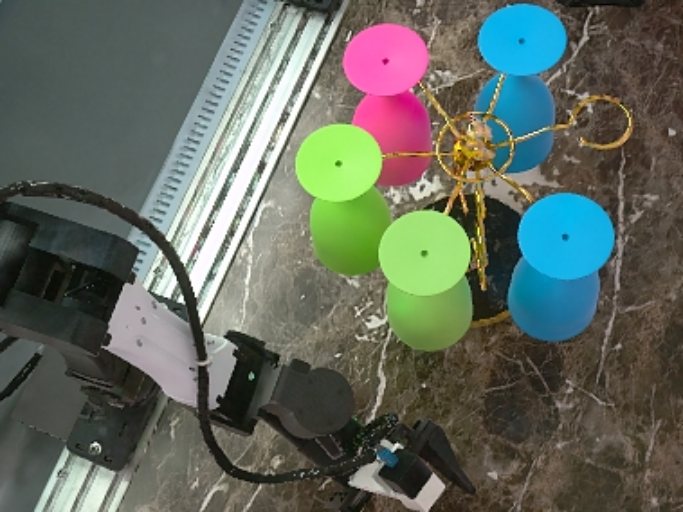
Query: Checking: how far is the green wine glass @ (350, 177) from my camera right now? Give it in mm.
Result: 899 mm
Query: how far between the gold wine glass rack @ (496, 253) and the green wine glass @ (350, 177)
Give it in mm.
Result: 317 mm
Query: Range to the gold wine glass rack @ (496, 253)? Give it in mm.
Result: 1163 mm
Query: Quick one: how much further out is the spot at (649, 309) than the spot at (63, 193)? Give it in mm.
Result: 383 mm
Query: Guess how far the spot at (357, 2) is from the lens. Give it in mm.
Result: 1323 mm
Query: Which is farther from the spot the photo was taken from, the spot at (391, 195) or the spot at (69, 255)?
Result: the spot at (391, 195)
